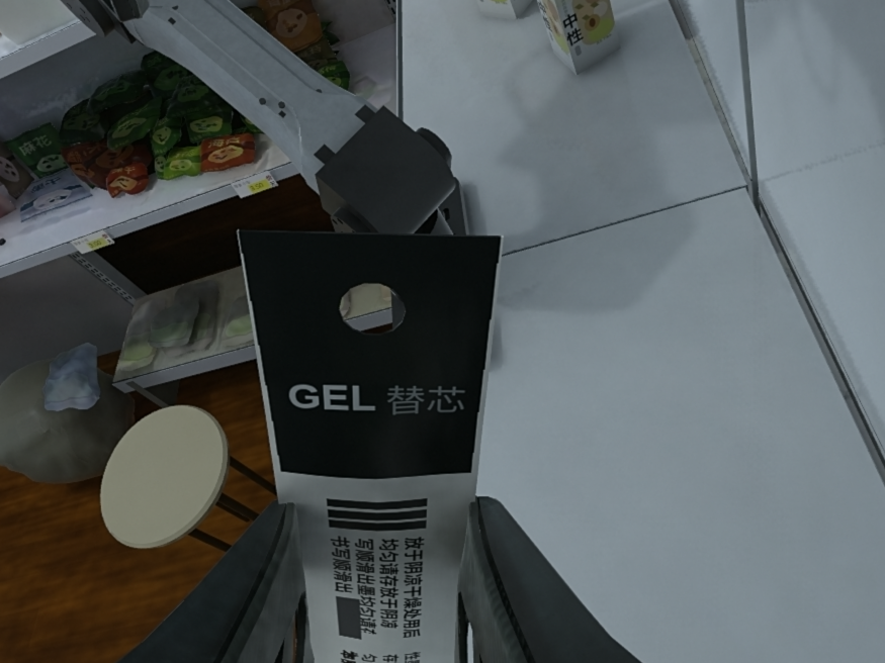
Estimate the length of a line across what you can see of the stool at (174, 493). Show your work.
True size ~ 27.2 cm
Edge pixels: (124, 544), (227, 441)
Size in the image = sqrt((227 - 124)**2 + (544 - 441)**2) = 146 px
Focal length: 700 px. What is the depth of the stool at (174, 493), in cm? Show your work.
Depth = focal length * true size / size in the image = 700 * 27.2 / 146 = 130.4 cm
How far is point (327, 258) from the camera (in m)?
0.070
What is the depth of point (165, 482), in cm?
140.4
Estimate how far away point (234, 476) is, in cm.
194.1
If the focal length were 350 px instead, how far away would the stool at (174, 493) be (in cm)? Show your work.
Depth = focal length * true size / size in the image = 350 * 27.2 / 146 = 65.2 cm
